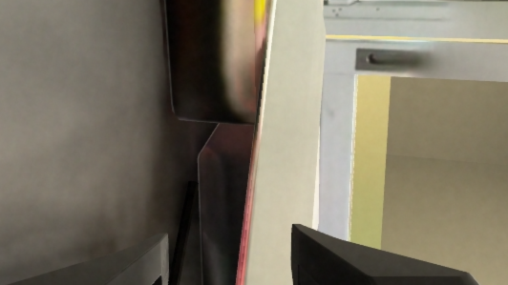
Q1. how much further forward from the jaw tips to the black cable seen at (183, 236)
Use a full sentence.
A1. In the pointing direction, the distance still to close between the jaws and the black cable seen at (183, 236) is 5.6 cm.

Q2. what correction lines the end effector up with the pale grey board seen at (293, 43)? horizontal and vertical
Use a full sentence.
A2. Relative to where the gripper currently aims, the pale grey board seen at (293, 43) lies 3.1 cm to the right and 5.4 cm up.

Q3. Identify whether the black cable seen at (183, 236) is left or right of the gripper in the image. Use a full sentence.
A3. Horizontally, the black cable seen at (183, 236) is offset from the gripper to the left.

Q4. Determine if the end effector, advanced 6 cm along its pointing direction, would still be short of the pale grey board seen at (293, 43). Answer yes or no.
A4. Yes

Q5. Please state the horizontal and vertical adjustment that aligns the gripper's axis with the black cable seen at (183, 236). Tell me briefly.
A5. Move 2.0 cm to the left and 2.7 cm down.

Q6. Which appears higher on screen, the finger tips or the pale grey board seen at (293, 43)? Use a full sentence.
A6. The pale grey board seen at (293, 43) is higher in the image.

